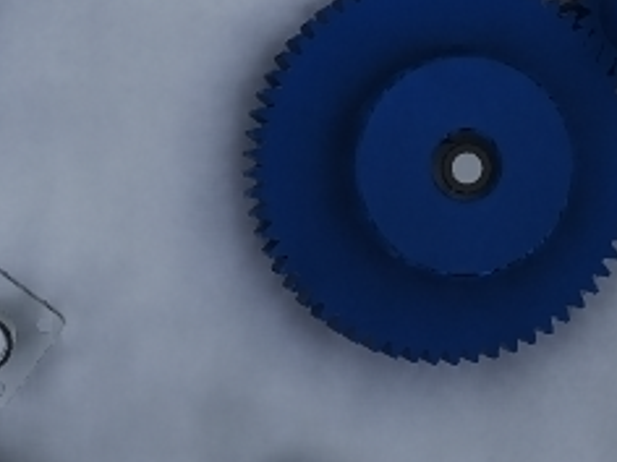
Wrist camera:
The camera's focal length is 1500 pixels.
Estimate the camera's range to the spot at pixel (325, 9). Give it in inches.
9.1 in.
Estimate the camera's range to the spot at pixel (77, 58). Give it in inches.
9.2 in.
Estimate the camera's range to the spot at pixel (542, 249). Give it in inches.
9.4 in.
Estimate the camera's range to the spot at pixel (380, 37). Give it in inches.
9.1 in.
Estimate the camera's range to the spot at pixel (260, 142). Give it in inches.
9.3 in.
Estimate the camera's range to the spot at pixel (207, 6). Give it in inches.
9.4 in.
